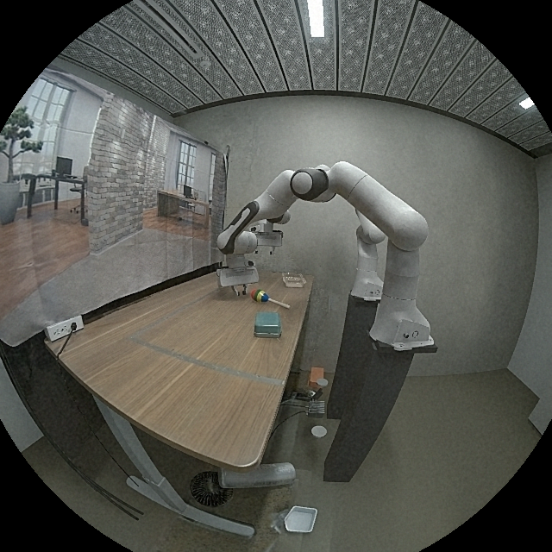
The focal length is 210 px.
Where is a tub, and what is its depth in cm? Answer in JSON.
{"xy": [297, 513], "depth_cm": 53.7}
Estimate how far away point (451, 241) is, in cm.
131.5
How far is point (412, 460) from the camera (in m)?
0.74
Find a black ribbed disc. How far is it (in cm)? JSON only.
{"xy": [215, 493], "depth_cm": 58.7}
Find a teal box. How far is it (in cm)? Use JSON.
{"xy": [272, 325], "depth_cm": 60.7}
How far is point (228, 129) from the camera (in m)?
1.55
